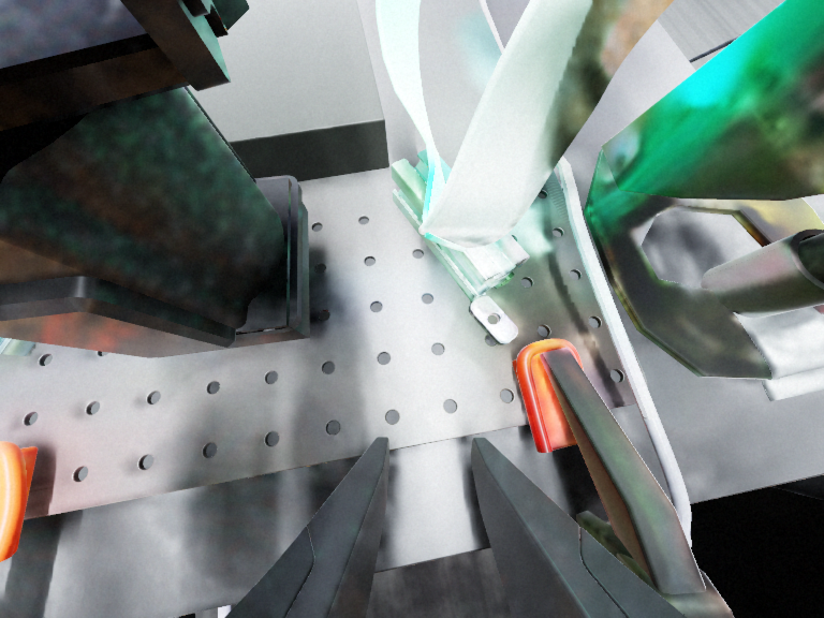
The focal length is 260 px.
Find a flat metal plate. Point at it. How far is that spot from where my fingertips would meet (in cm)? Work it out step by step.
Where the fingertips would meet: at (430, 444), depth ≈ 8.7 cm
Flat metal plate: at (504, 326), depth ≈ 11.9 cm
Ahead = object depth − fingertip depth = 11.9 − 8.7 = 3.2 cm
Right of the fingertips ≈ 3.6 cm
Down from the fingertips ≈ -3.7 cm
Straight-line distance = √(ahead² + right² + down²) = √(3.2² + 3.6² + (-3.7)²) = 6.1 cm
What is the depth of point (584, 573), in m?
0.042
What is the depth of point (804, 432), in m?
0.122
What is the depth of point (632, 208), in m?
0.155
